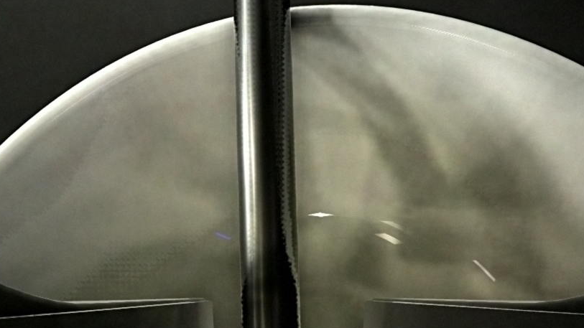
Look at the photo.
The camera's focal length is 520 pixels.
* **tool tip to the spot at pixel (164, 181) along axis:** 21 millimetres
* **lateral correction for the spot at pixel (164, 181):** left
